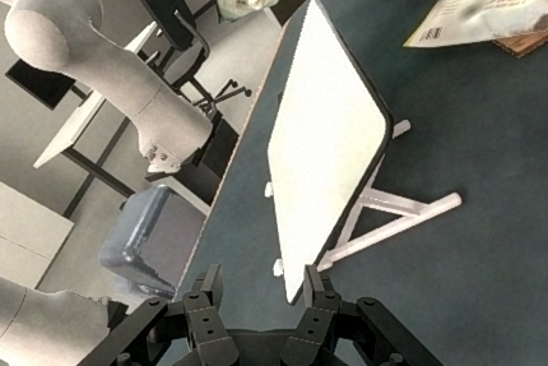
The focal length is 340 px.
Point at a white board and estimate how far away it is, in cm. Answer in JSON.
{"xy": [329, 160], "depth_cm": 29.7}
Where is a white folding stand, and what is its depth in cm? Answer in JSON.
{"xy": [412, 212], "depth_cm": 34.4}
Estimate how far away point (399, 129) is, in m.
0.431
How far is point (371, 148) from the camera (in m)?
0.228
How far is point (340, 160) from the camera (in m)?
0.274
